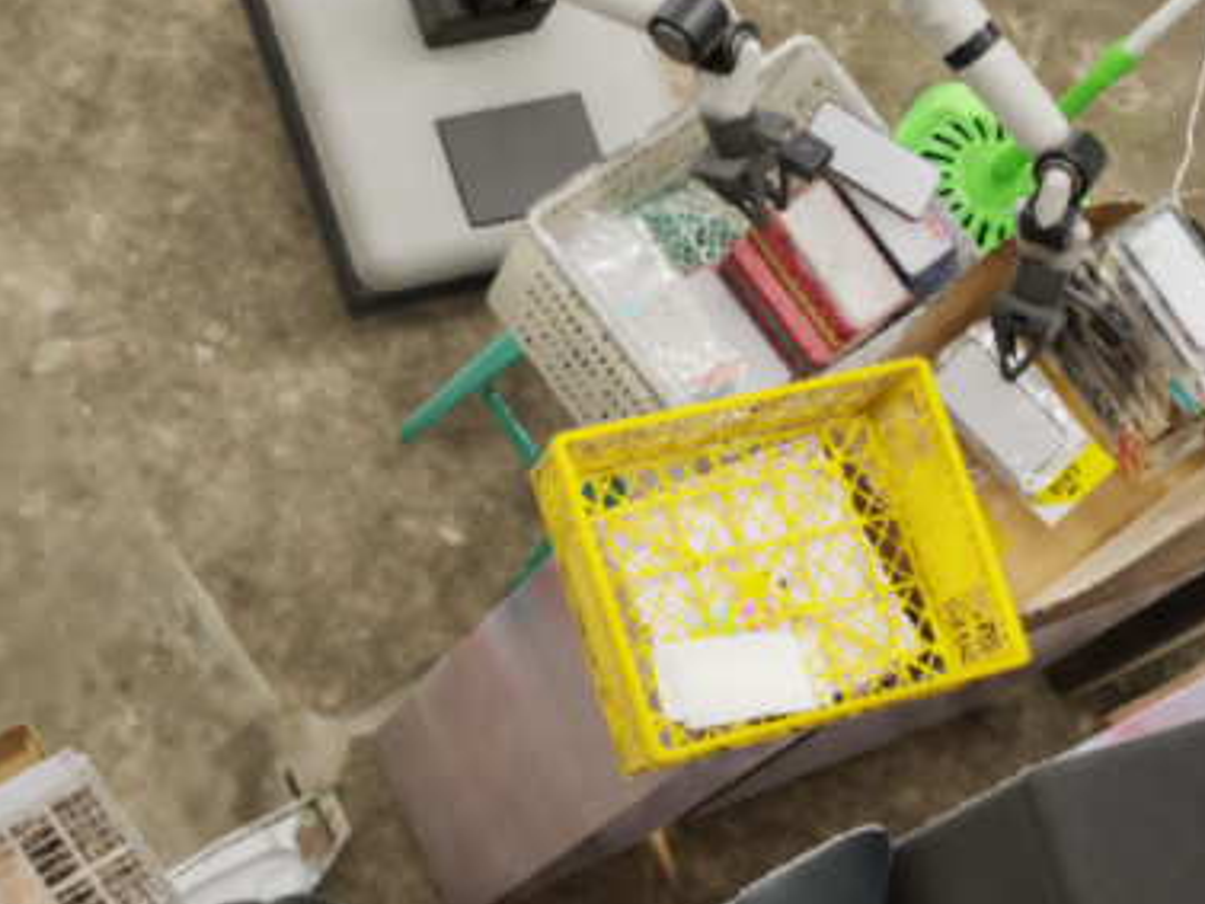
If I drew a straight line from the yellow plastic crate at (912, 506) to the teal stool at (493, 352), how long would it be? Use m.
0.74m.
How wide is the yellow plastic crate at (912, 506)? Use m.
0.40m.
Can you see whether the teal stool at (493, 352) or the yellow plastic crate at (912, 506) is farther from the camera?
The teal stool.
